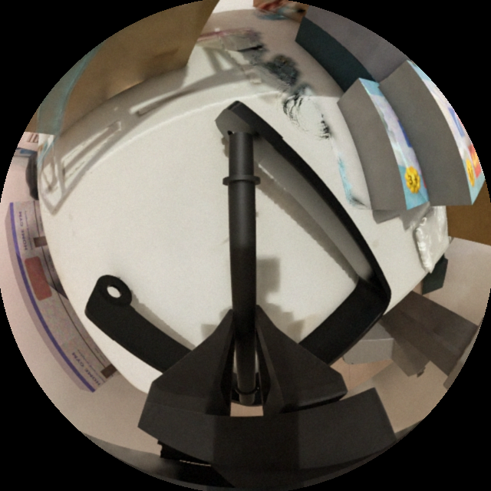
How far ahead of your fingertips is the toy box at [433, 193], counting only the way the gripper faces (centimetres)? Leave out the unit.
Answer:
1.5
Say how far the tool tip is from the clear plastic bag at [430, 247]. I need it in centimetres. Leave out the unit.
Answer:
27.7
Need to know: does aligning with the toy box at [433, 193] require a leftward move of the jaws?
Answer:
no
